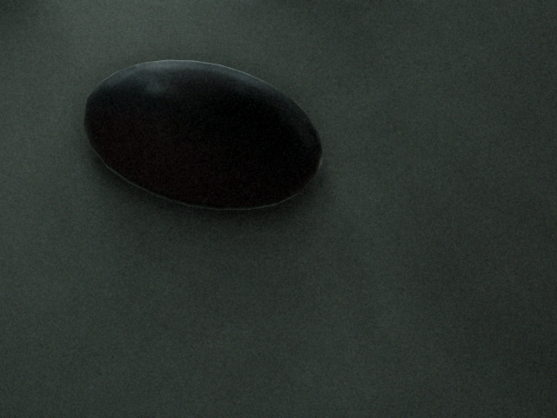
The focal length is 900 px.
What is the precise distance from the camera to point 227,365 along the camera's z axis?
33.1 centimetres

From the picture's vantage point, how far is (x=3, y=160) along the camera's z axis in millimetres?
360

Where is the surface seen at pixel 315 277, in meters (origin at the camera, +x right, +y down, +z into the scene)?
(0.015, 0.027, 0.357)

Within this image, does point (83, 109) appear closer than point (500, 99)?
Yes

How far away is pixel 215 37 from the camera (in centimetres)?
41.4

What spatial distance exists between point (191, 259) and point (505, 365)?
0.13 metres

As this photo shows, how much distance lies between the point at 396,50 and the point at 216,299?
161mm

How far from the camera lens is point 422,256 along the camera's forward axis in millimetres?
371

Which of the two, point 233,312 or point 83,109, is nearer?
point 233,312

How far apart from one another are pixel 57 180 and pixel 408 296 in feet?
0.49

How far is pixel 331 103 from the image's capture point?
0.41m

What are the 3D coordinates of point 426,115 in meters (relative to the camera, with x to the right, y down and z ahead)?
(0.068, -0.043, 0.412)

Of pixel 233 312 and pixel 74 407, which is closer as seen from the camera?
pixel 74 407

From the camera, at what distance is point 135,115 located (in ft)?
1.15

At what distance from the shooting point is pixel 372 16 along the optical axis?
43.9cm

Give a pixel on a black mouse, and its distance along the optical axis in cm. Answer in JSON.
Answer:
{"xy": [271, 144], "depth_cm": 35.4}

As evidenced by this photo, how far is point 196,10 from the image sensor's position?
0.42m

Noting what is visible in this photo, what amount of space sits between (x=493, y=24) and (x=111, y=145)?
0.691ft
